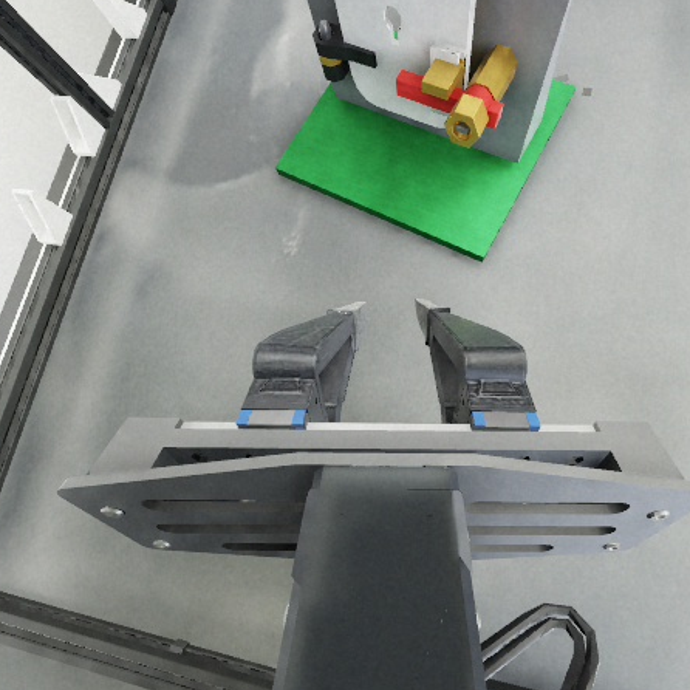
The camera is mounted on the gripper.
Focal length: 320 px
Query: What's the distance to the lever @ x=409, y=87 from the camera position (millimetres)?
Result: Roughly 216mm from the viewpoint.
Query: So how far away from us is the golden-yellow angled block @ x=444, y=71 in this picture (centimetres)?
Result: Estimated at 20.1cm.
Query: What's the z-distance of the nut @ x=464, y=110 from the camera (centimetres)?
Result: Close to 19.3cm.
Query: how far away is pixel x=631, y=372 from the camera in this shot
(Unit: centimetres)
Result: I'd estimate 19.5cm.
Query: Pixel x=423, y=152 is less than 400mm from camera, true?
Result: yep
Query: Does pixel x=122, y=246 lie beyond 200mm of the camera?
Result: yep
